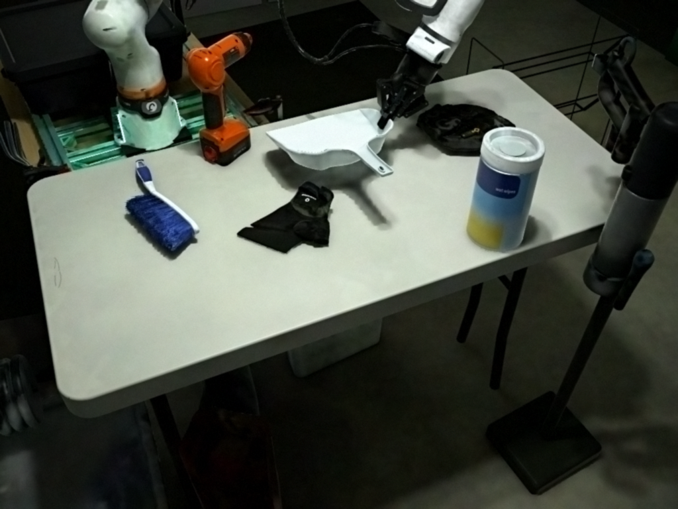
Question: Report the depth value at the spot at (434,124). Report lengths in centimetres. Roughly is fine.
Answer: 152

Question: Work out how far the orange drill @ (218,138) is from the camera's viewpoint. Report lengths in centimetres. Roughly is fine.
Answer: 141

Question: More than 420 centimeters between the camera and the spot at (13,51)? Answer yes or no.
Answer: No

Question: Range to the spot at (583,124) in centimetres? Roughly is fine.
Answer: 310

